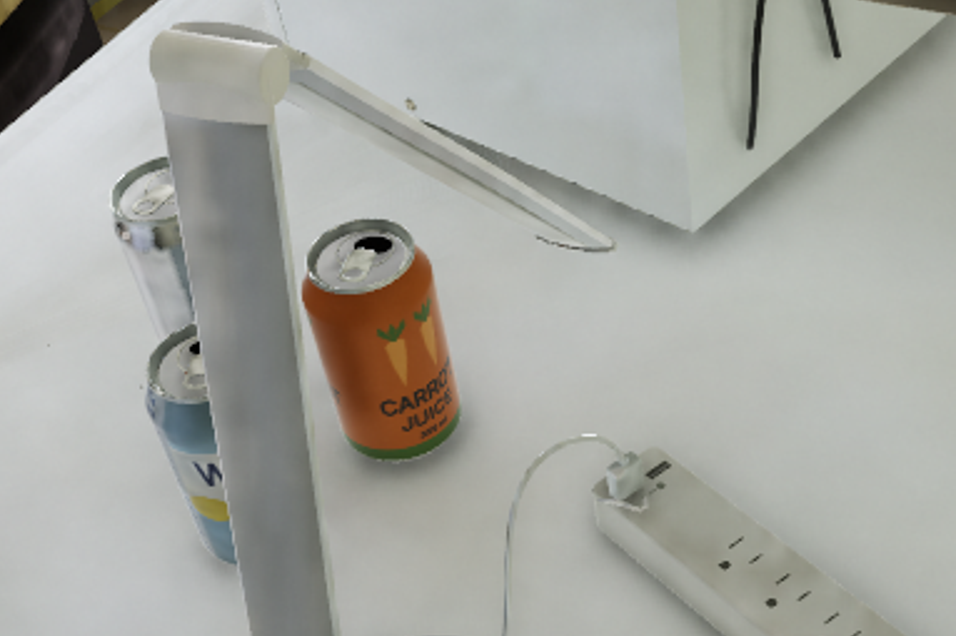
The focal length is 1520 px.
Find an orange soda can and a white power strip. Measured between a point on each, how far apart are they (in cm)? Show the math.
Orange soda can: pixel (398, 322), depth ≈ 73.0 cm
White power strip: pixel (660, 512), depth ≈ 70.6 cm
Gap across the image ≈ 15.0 cm
Depth gap = 73.0 - 70.6 = 2.4 cm
Straight-line distance = sqrt(gap across the image^2 + depth gap^2) = sqrt(15.0^2 + 2.4^2) = 15.2 cm
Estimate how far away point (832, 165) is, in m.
0.90
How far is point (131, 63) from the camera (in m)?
1.15
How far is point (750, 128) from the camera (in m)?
0.84
